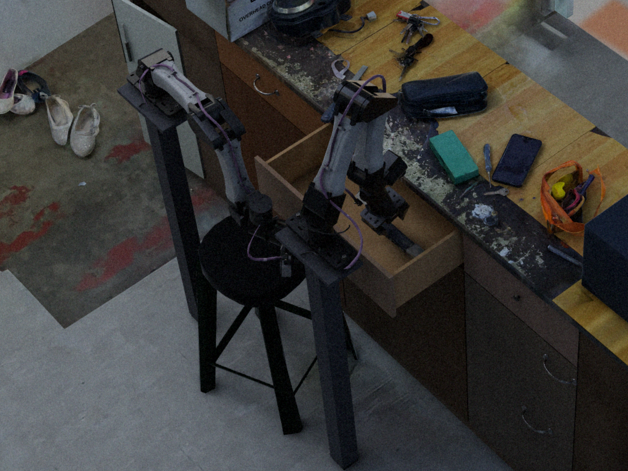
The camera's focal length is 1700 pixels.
From the lens, the stool at (280, 387) is about 4.65m away.
Along the camera's viewing axis, the point at (111, 426) is 4.86m out.
The depth of the point at (164, 293) is 5.16m.
The estimated depth of the orange tool bag at (558, 218) from the camera is 3.97m.
Straight-line distance, the black zip pouch at (441, 104) to the orange tool bag at (558, 218): 0.50m.
